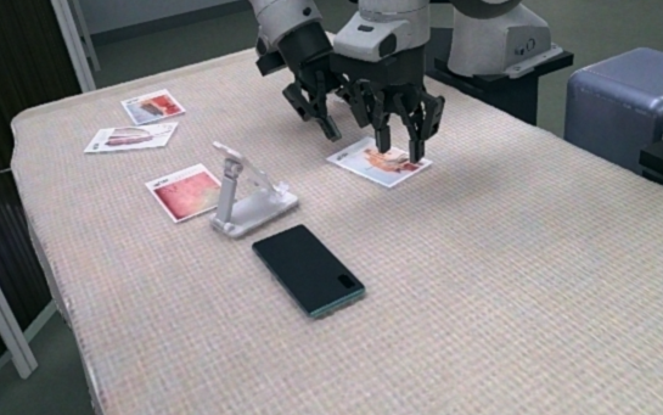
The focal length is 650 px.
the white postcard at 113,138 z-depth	45.6 inches
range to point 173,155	42.6 inches
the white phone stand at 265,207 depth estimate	35.0 inches
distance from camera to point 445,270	29.3 inches
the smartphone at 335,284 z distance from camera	28.8 inches
